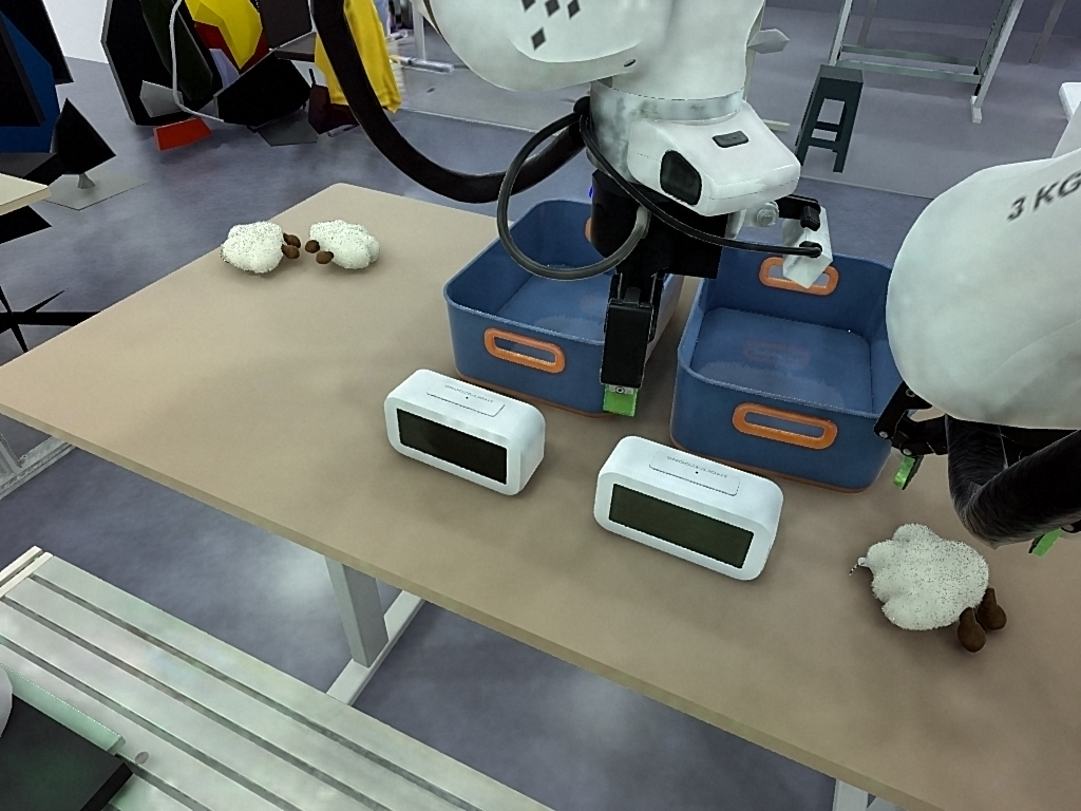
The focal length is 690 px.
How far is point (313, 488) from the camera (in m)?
0.599
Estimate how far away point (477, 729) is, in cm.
132.5
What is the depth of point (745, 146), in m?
0.373
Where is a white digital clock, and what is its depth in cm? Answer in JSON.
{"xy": [509, 452], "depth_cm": 56.3}
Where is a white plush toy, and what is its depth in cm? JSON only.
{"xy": [360, 249], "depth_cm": 87.6}
